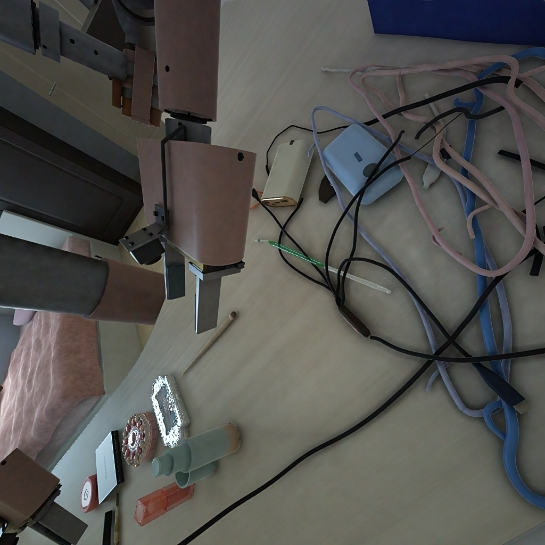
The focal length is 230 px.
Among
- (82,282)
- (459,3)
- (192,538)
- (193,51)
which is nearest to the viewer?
(193,51)

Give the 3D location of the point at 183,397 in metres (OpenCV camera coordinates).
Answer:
(-0.158, 0.222, 0.413)

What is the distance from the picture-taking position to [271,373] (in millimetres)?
325

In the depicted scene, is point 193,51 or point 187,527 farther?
point 187,527

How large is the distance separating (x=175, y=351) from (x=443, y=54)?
0.63m

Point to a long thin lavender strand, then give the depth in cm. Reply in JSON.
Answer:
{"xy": [365, 126], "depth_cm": 31.2}

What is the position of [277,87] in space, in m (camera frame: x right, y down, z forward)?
(0.011, -0.398, 0.501)

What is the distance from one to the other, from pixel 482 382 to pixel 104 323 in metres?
2.32

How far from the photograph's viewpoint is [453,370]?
217 mm

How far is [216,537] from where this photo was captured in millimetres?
307

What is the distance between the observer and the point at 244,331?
1.225ft

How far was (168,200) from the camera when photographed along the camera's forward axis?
0.19 m

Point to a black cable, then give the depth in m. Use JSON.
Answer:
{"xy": [465, 87], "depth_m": 0.240}

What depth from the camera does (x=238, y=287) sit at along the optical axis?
407mm

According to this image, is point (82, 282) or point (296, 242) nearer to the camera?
point (296, 242)

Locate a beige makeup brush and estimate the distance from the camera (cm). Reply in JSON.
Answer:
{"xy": [228, 322], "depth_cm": 38.9}

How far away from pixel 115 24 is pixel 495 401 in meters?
1.59

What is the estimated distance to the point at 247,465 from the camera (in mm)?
309

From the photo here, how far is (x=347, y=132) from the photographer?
312 millimetres

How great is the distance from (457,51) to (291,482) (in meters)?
0.57

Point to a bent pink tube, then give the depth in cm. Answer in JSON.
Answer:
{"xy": [521, 255], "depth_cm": 17.8}
